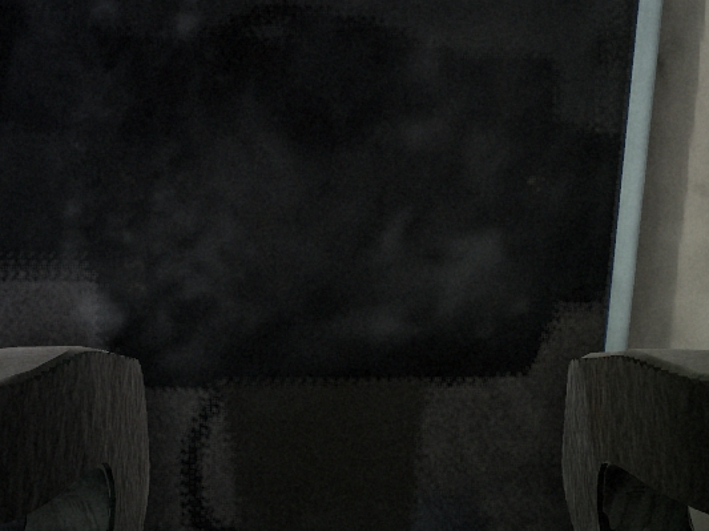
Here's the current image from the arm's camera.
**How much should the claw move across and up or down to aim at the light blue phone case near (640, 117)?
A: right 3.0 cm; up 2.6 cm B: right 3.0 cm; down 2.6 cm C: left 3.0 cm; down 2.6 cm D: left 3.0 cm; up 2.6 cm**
A

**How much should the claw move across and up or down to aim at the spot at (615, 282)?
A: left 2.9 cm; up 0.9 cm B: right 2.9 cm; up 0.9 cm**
B

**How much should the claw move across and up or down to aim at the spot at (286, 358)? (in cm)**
Left 0.7 cm; up 0.0 cm.

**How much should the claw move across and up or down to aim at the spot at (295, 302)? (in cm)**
Left 0.6 cm; up 0.7 cm.

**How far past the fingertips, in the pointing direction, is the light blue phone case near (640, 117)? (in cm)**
1.6 cm.

